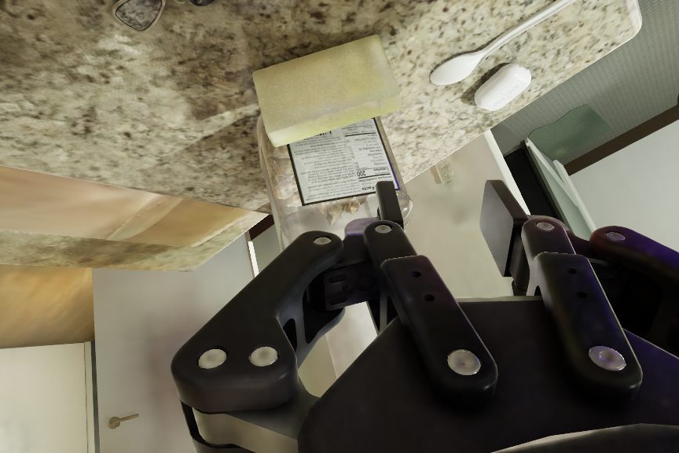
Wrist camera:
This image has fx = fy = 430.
<question>Measure the width of the yellow sponge seen at column 345, row 87 from the image.</question>
<answer>70mm</answer>
<question>What's nearer the camera in this picture, the yellow sponge seen at column 345, row 87 or the white spoon seen at column 471, row 60?</question>
<answer>the yellow sponge</answer>
<question>How much distance lies between the yellow sponge seen at column 345, row 87 and the white spoon seen at column 471, row 60, point to point?</question>
<answer>149mm</answer>
